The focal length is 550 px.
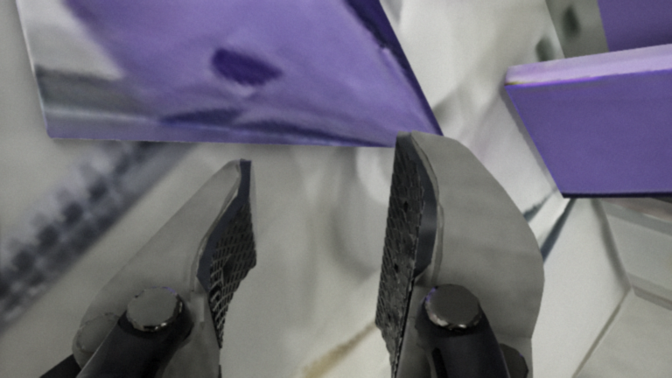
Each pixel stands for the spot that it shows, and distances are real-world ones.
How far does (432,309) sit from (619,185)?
18.3 cm

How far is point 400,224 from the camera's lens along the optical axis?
10.5 centimetres

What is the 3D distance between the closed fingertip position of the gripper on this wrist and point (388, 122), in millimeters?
55

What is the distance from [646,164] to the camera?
0.210 meters

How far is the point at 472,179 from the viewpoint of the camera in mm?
89

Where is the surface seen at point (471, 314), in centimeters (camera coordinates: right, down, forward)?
(1.9, 1.7, 7.6)

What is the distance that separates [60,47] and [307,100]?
2.58 inches

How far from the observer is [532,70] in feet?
0.665

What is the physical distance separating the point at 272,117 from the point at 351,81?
0.093 feet

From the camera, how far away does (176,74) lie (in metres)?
0.137

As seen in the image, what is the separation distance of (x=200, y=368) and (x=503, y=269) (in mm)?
52

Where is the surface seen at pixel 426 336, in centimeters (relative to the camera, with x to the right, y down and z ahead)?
(1.3, 2.1, 7.6)

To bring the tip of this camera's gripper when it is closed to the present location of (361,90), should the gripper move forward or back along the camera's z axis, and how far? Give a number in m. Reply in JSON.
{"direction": "forward", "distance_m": 0.038}

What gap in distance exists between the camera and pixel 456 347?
7.2cm

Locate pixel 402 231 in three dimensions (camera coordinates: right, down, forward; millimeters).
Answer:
(13, 8, 104)

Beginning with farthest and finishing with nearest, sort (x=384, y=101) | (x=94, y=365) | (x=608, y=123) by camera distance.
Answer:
1. (x=608, y=123)
2. (x=384, y=101)
3. (x=94, y=365)

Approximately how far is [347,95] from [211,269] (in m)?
0.085

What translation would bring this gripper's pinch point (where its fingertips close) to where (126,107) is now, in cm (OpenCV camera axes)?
(-4.8, -1.6, 0.1)

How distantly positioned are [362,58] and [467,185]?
3.51 inches

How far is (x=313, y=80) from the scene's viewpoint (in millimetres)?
159

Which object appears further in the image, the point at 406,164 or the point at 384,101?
the point at 384,101

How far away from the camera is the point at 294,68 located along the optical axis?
15.5 centimetres

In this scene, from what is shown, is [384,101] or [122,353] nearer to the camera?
[122,353]

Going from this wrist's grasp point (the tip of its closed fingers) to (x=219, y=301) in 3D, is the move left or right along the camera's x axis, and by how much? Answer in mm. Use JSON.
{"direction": "left", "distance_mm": 20}

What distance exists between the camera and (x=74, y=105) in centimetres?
12.6

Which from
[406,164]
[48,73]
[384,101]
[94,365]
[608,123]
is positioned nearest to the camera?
[94,365]
